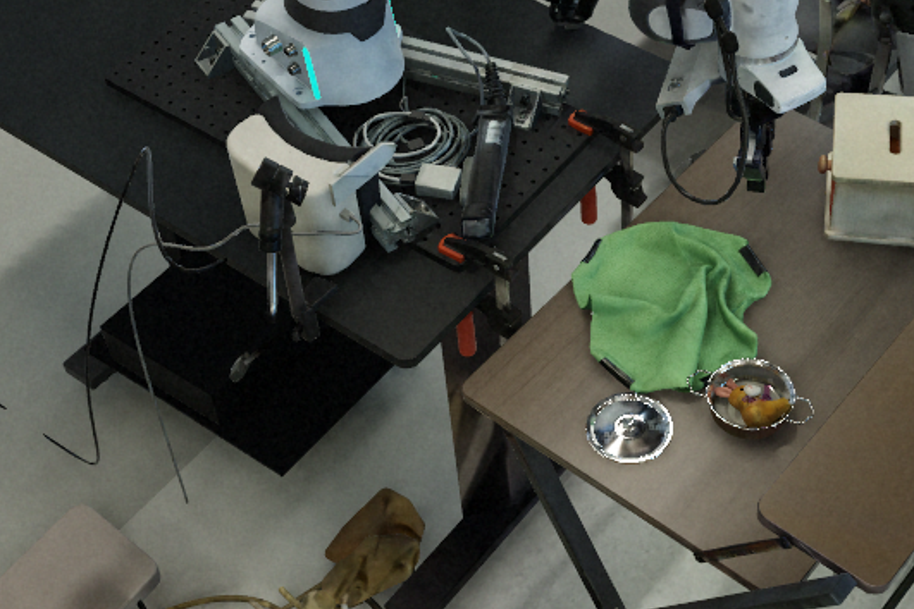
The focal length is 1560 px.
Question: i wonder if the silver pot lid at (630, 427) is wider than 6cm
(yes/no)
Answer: yes

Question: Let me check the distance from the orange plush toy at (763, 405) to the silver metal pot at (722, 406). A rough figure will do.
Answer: about 6cm

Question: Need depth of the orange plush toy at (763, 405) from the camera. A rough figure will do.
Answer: about 173cm

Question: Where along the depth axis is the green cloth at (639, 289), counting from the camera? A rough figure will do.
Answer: about 188cm

